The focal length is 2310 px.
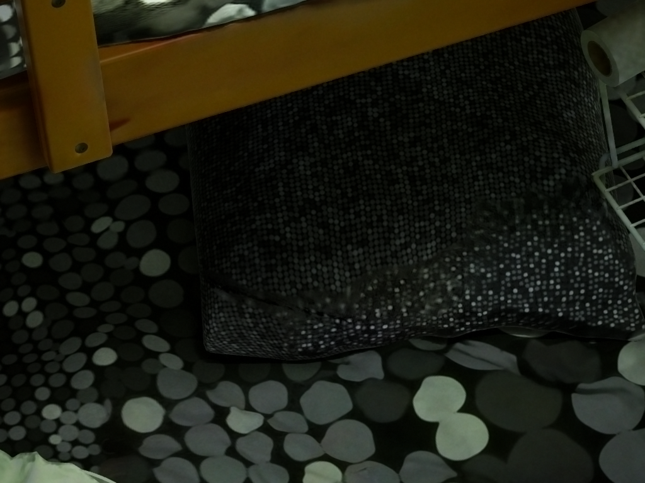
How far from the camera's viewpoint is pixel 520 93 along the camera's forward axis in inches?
98.55

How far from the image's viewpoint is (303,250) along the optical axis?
239.9 centimetres

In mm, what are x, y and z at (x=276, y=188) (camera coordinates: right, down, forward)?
(-49, -56, 2434)

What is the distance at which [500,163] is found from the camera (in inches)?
95.92

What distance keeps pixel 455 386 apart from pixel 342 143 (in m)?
0.289

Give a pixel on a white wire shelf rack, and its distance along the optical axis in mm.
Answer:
(601, 171), 2402 mm

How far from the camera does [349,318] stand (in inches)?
94.30

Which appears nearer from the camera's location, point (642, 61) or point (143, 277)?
point (642, 61)

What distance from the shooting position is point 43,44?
5.398 feet

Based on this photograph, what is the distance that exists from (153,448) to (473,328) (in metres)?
0.356

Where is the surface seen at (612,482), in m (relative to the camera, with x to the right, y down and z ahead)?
(0.293, 0.243, 2.326)

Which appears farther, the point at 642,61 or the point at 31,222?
the point at 31,222

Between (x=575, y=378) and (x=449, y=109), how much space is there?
12.64 inches

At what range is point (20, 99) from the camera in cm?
171.4

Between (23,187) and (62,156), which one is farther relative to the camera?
(23,187)

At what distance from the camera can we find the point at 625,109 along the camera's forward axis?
8.801 feet

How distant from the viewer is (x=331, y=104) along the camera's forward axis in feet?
8.160

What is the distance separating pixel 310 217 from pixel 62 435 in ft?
1.123
